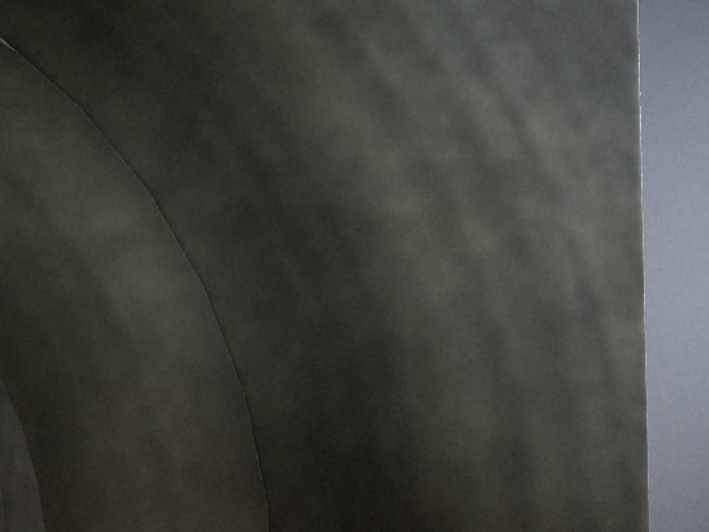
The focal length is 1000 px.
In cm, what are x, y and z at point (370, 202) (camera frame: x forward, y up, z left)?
(8.5, 0.5, -0.1)

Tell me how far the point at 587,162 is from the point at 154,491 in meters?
0.047

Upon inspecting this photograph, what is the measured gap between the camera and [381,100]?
86 mm

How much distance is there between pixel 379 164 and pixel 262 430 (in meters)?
0.024

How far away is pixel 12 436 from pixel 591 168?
2.78 inches

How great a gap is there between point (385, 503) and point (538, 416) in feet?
0.048

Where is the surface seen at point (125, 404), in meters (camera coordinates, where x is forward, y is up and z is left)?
(0.089, -0.012, 0.020)

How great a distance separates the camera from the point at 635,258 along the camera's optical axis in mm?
85

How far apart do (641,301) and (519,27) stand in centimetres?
2.6

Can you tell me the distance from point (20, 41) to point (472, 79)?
39mm

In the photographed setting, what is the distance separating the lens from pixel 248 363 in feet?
0.276

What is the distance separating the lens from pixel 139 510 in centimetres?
8.8

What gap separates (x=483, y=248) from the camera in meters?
0.085

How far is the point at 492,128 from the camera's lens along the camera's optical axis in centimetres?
8.6

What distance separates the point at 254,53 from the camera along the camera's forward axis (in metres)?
0.086

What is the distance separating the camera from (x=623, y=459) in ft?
0.274

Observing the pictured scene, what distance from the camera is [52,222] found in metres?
0.090

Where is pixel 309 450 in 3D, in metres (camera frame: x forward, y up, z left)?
(0.084, -0.015, 0.004)
